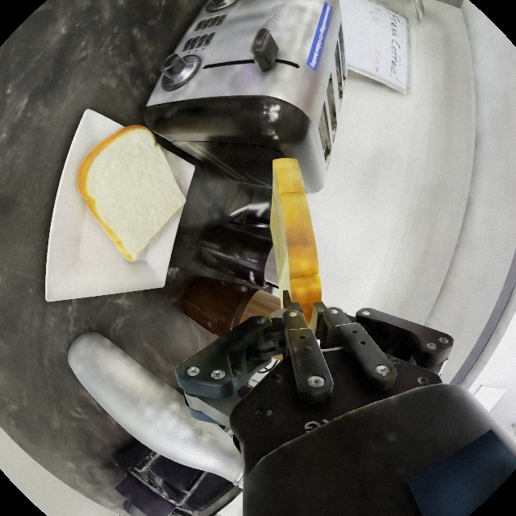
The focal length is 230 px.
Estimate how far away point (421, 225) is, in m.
0.41
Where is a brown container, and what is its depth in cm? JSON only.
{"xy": [218, 314], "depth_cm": 36.4}
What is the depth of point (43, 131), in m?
0.11
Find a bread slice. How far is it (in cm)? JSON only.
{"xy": [295, 226], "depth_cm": 15.5}
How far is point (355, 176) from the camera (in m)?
0.45
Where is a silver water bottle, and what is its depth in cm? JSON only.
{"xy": [151, 413], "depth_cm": 15.2}
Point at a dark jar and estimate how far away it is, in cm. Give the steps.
Location: (239, 263)
Edge pixels: (232, 276), (245, 232)
Span in pixels = sqrt((245 - 232)^2 + (276 - 232)^2) = 46 px
Actual span ≈ 8.3 cm
Depth = focal length * actual span / span in pixels = 230 * 8.3 / 46 = 41.5 cm
